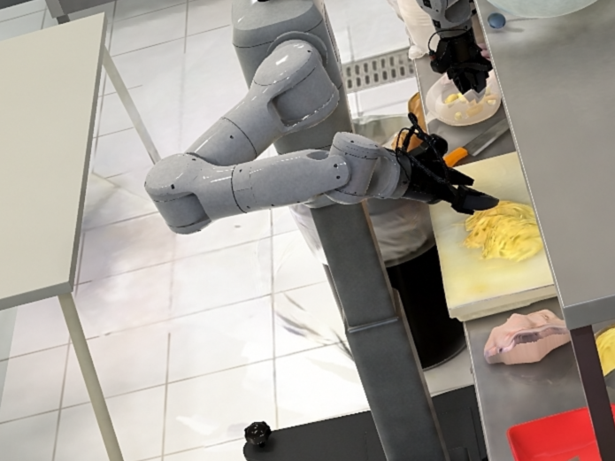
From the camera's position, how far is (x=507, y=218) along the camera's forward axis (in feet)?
10.488

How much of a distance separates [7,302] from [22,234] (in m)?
0.237

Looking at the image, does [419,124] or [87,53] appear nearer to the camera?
[419,124]

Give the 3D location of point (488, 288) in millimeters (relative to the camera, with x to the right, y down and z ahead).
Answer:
(315, 100, 3067)

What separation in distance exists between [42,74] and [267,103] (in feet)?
5.434

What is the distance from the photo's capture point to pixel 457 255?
10.476ft

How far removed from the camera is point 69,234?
3.804 meters

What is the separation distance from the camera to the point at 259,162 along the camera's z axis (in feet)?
9.343

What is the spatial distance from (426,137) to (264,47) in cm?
45.5

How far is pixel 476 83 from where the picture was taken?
11.681 feet

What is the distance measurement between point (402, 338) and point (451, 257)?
0.392 meters

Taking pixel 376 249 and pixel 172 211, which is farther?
pixel 376 249

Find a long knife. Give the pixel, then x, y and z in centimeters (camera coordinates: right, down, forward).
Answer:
(457,153), at (29.9, -15.3, 350.5)

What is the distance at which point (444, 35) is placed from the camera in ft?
11.527

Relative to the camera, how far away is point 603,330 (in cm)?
283.2

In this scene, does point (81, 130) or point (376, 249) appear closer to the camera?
point (376, 249)

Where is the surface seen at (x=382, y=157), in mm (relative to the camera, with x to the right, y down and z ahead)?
(121, -117, 2842)

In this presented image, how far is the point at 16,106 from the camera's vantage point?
4.406 meters
